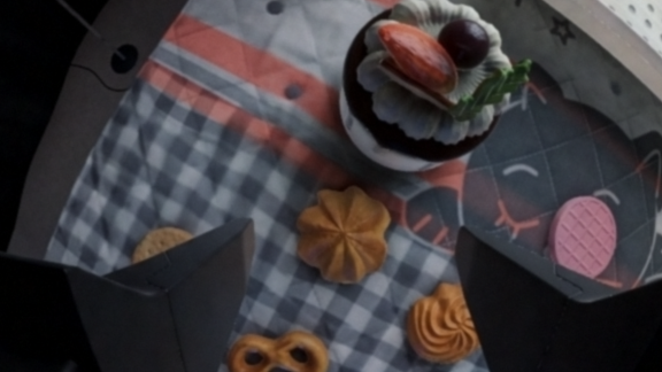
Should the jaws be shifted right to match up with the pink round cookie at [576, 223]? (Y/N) Y
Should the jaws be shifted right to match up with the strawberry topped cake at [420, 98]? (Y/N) Y
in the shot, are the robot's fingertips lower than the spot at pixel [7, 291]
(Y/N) N
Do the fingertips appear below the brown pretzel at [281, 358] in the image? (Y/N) N
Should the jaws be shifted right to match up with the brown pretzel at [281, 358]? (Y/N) N
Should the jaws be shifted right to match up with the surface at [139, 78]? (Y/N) N
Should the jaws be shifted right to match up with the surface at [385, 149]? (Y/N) Y
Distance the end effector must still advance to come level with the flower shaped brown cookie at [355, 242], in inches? about 2.0 inches
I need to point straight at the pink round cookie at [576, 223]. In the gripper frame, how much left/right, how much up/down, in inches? right 4.7 inches; down 1.0 inches
